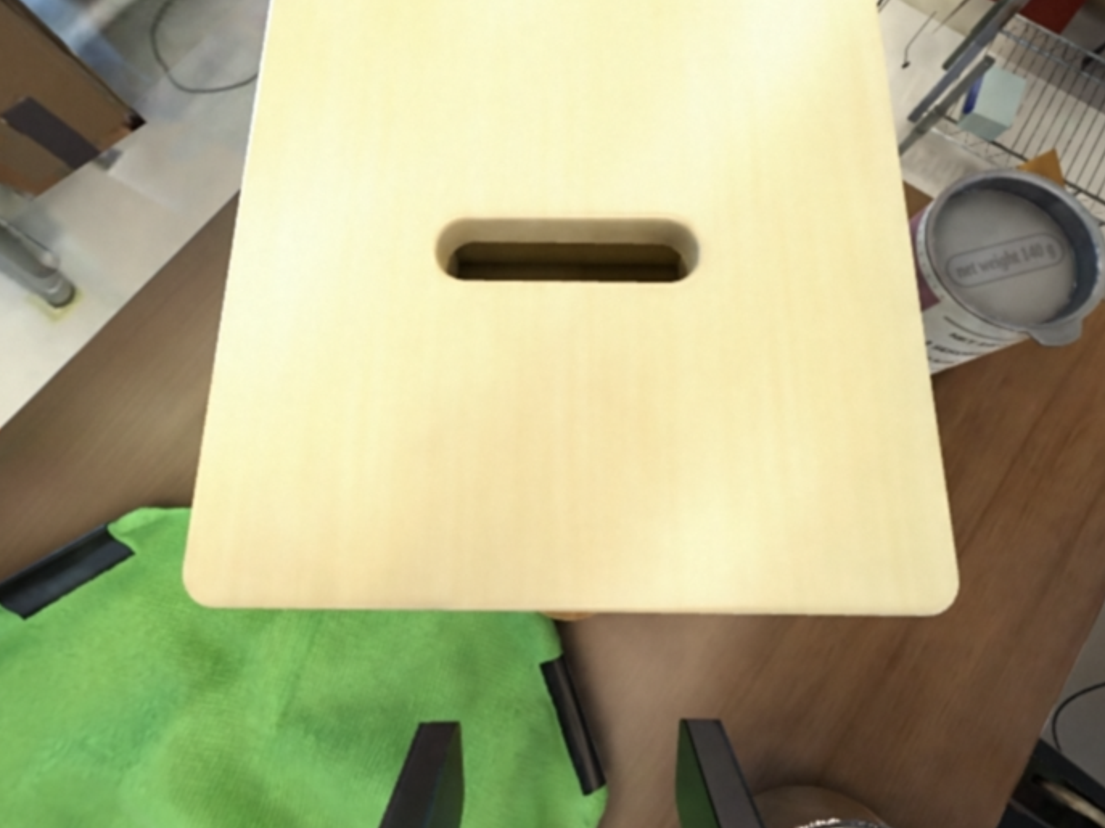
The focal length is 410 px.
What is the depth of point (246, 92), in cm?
103.9
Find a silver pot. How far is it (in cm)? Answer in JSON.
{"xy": [782, 822], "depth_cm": 14.9}
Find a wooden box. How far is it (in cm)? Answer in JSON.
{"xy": [573, 417], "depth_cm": 8.3}
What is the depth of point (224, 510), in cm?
7.9
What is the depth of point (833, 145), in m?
0.093
